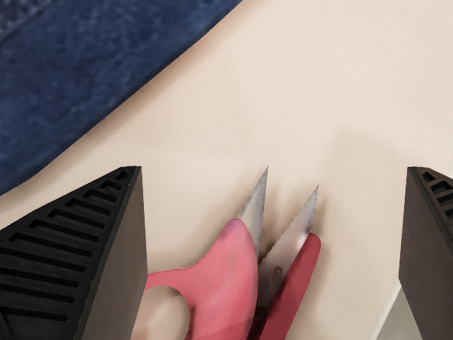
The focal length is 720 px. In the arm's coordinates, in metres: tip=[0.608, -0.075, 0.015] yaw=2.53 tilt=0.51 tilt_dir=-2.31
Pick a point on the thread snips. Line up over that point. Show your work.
Thread snips: pixel (232, 293)
Spot straight below the gripper: (256, 218)
Gap right in the picture: about -0.008 m
Gap up in the picture: about -0.020 m
Picture right, in the arm's axes = (cos(yaw), sin(yaw)) = (cos(2.53), sin(2.53)) = (-0.819, 0.574)
Picture up, in the arm's axes = (-sin(yaw), cos(yaw)) = (-0.574, -0.819)
Move = gap right * picture right + gap up * picture up = -0.008 * (-0.819, 0.574) + (-0.020) * (-0.574, -0.819) = (0.018, 0.012) m
Target = tip + move = (0.608, -0.075) + (0.018, 0.012) = (0.626, -0.063) m
Length of the move = sqrt(0.018^2 + 0.012^2) = 0.022 m
Lined up to begin with (within 0.02 m)? 0.022 >= 0.02, so no
